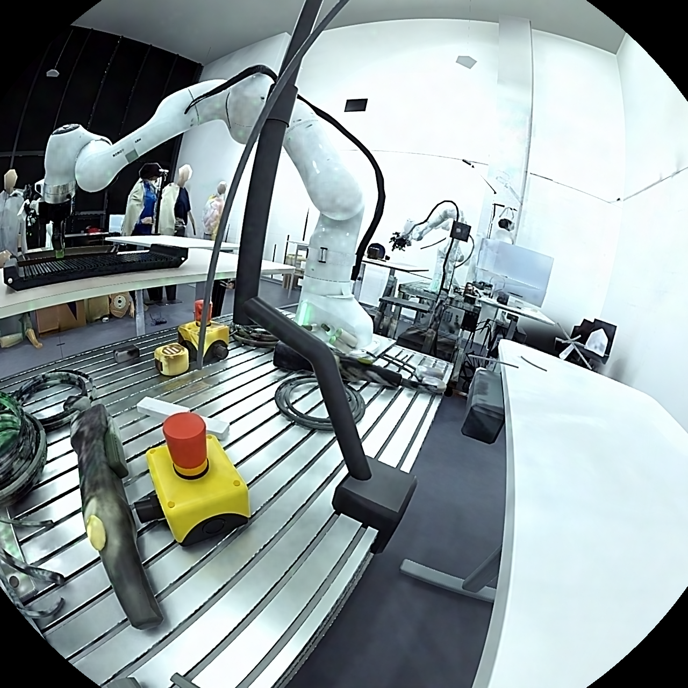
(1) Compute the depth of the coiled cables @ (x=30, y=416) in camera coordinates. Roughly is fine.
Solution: 19 cm from the camera.
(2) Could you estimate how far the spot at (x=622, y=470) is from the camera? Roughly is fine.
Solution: Close to 23 cm.
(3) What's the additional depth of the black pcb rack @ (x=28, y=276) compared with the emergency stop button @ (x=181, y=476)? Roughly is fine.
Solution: 12 cm farther.
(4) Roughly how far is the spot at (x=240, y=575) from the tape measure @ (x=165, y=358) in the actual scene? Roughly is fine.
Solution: It comes to 35 cm.
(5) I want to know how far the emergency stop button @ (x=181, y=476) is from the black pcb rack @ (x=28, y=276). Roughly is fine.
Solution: About 54 cm.
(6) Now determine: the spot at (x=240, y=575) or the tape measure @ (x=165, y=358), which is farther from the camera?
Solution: The tape measure @ (x=165, y=358) lies farther out.
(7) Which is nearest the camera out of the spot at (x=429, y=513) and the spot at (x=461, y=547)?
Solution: That's the spot at (x=461, y=547).
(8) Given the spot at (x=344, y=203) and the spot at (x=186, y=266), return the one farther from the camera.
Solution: The spot at (x=186, y=266) is further away.
